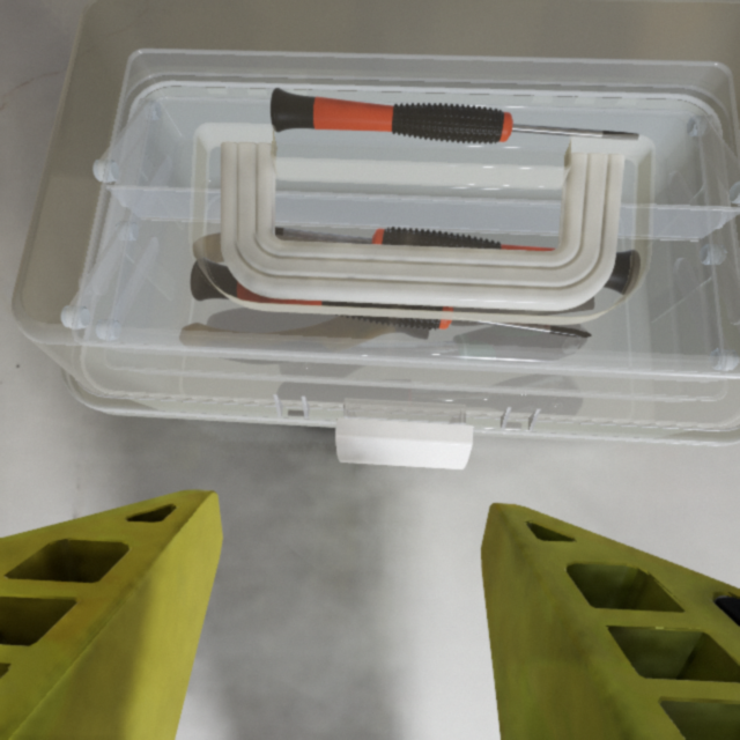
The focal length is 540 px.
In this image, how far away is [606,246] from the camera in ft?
0.538

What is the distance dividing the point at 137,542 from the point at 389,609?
208mm

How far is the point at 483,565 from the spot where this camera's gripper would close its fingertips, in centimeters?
2.5

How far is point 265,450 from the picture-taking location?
0.274 metres

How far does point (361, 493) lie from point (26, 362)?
0.638ft

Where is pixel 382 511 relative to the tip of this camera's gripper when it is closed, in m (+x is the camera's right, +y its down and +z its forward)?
(0.009, 0.044, 0.167)

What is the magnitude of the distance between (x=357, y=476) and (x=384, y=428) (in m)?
0.088

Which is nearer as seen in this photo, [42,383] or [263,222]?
[263,222]

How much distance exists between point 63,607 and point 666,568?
7.3 centimetres

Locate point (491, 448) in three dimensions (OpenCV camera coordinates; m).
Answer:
(0.061, 0.039, 0.271)

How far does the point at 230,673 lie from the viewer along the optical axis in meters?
0.249

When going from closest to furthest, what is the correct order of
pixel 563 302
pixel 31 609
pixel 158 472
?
pixel 31 609
pixel 563 302
pixel 158 472

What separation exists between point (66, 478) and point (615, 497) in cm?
27.5

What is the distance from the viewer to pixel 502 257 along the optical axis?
16.4 cm

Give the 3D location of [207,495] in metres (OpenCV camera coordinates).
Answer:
(-0.026, 0.020, 0.088)

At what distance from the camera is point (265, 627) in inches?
9.98

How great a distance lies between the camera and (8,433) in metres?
0.281

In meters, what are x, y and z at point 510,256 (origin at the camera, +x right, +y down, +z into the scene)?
(0.043, -0.035, 0.164)

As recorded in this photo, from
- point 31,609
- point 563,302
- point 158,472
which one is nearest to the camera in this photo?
point 31,609

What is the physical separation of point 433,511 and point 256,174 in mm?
174

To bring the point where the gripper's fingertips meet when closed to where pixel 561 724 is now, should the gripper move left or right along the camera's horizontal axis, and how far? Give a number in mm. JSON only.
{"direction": "right", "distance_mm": 24}

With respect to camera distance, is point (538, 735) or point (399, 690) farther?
point (399, 690)

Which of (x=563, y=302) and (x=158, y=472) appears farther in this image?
(x=158, y=472)

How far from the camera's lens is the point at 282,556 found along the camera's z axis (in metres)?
0.261

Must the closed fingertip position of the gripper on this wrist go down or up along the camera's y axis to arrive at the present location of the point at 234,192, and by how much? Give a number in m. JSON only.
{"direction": "up", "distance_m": 0.084}

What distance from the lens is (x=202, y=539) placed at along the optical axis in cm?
8.6

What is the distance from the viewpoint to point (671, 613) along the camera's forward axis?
2.38 inches
